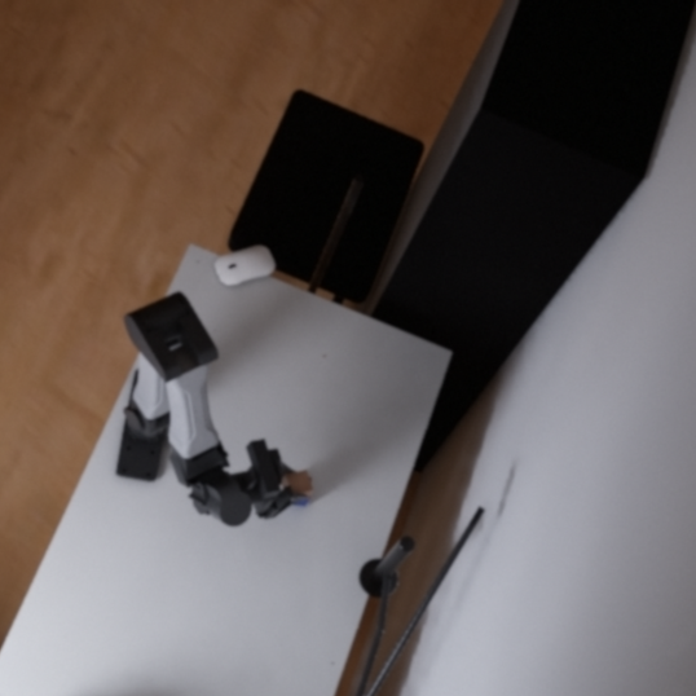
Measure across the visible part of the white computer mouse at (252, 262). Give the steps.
Actual size ≈ 10.2 cm
Endpoints: (218, 272), (271, 257)
Apparent size = √((271 − 218)² + (272 − 257)²) = 55 px
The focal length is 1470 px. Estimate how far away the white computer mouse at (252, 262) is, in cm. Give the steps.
Depth = focal length × actual size ÷ apparent size = 1470 × 10.2 ÷ 55 = 272.6 cm
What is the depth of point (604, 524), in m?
1.69
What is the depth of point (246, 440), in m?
2.56
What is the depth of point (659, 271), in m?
1.94
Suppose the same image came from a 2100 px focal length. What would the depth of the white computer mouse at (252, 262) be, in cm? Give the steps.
Depth = focal length × actual size ÷ apparent size = 2100 × 10.2 ÷ 55 = 389.5 cm
